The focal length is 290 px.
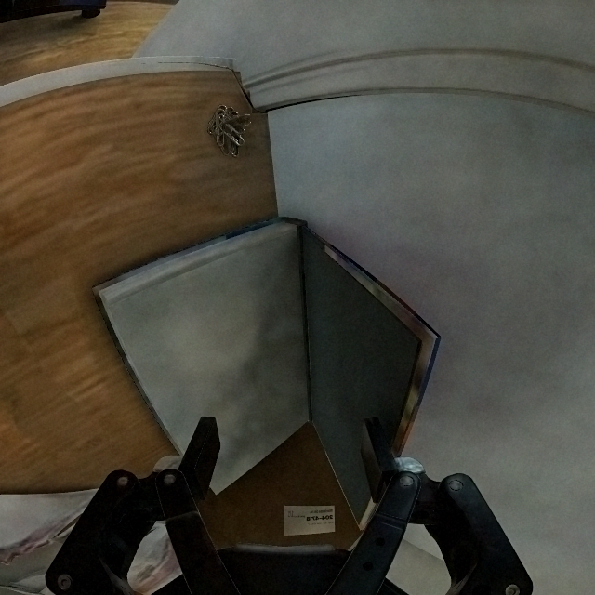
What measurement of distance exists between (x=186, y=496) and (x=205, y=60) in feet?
0.822

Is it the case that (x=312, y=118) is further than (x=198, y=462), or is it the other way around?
(x=312, y=118)

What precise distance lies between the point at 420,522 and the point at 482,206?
0.493 ft

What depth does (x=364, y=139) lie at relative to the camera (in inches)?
6.14

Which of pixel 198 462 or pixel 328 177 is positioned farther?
pixel 328 177

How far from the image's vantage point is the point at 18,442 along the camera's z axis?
0.383ft

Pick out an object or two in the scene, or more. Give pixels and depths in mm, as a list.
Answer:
- paper clips [231, 125]: 172 mm
- book [210, 310]: 178 mm

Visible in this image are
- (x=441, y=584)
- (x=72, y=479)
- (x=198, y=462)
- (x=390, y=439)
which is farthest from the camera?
(x=441, y=584)

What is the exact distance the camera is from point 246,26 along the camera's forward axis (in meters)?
0.146

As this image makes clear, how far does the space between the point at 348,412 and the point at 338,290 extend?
0.283ft

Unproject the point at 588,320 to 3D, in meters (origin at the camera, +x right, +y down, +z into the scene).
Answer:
(0.157, 0.012, 0.099)

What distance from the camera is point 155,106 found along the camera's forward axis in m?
0.136

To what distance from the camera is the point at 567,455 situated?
124 mm

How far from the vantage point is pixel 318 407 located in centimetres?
27.7

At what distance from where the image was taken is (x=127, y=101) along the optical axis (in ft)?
0.403

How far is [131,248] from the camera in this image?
16.0 centimetres

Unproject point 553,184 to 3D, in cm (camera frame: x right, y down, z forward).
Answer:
(12.2, -5.4, 9.2)

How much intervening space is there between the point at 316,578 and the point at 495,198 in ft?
0.567
